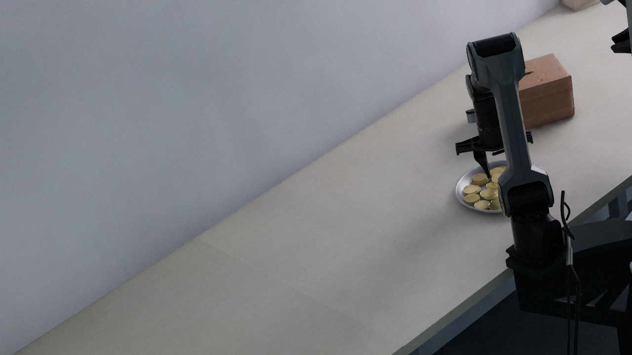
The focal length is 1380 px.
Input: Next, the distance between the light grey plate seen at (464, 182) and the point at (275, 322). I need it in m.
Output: 0.56
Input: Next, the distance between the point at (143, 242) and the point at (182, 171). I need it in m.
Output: 0.18
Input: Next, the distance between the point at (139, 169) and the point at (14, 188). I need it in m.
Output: 0.30
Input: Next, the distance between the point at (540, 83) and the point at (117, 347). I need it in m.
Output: 1.12
